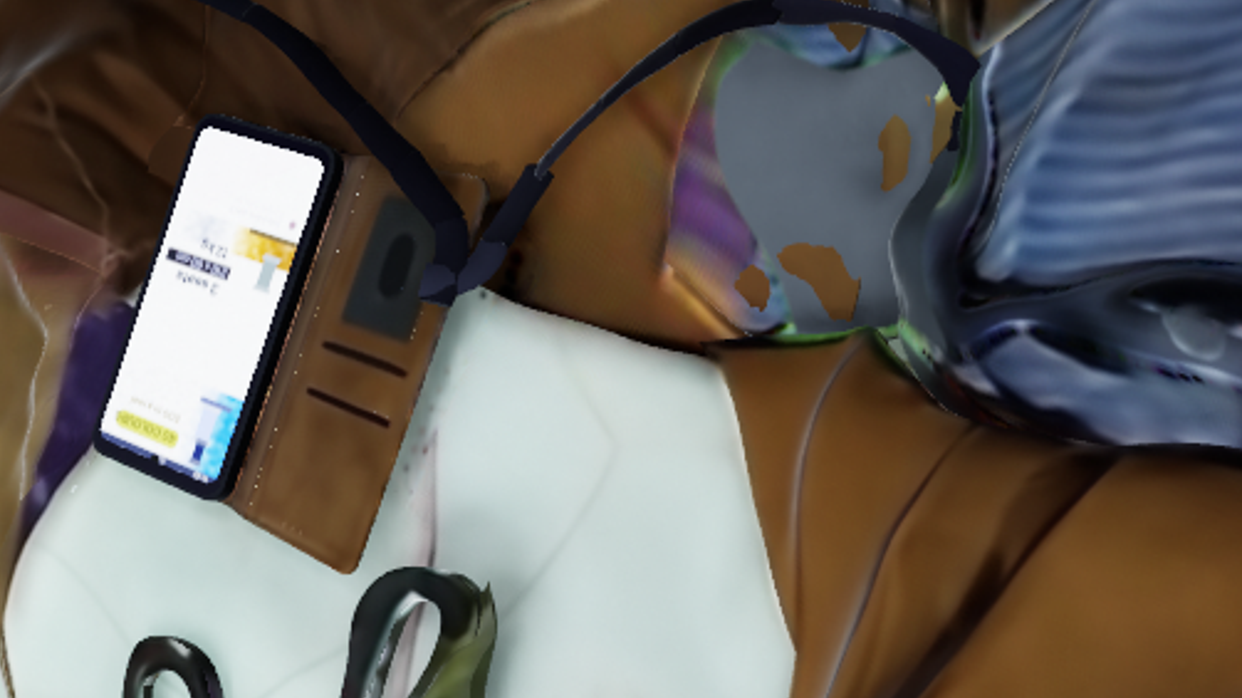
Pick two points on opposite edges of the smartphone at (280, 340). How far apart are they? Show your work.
True span ~ 16.3 cm
Opposite edges: (225, 504), (344, 153)
Span in the image = sqrt((344 - 225)**2 + (504 - 153)**2) = 371 px
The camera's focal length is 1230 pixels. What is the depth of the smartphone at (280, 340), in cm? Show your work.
Depth = focal length * true span / span in the image = 1230 * 16.3 / 371 = 54.0 cm
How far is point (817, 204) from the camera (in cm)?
40.6
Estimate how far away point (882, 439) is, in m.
0.351
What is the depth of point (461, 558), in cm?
49.2
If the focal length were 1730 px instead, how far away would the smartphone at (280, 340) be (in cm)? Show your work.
Depth = focal length * true span / span in the image = 1730 * 16.3 / 371 = 76.0 cm
